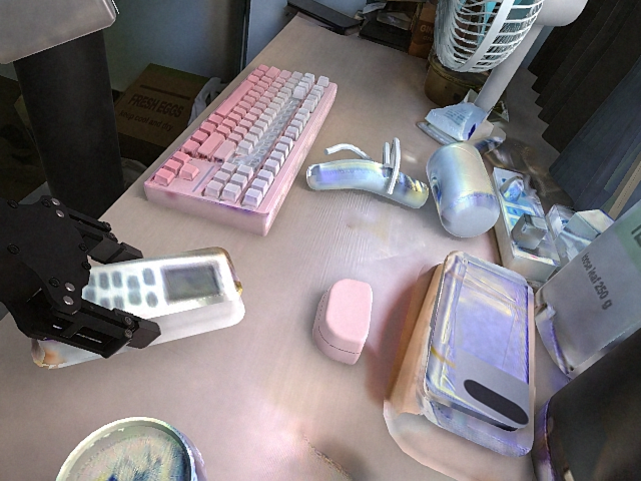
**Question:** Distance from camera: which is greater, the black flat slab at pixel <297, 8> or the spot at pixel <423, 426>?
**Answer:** black flat slab at pixel <297, 8>

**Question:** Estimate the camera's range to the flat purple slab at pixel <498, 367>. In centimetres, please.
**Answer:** 36.5

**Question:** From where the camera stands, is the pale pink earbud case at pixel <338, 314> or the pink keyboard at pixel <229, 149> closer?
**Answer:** pale pink earbud case

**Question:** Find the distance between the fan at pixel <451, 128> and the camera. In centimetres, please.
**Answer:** 67.8

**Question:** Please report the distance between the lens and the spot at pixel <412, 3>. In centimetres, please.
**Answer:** 96.0

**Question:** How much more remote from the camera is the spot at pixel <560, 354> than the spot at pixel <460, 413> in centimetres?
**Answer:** 8.7

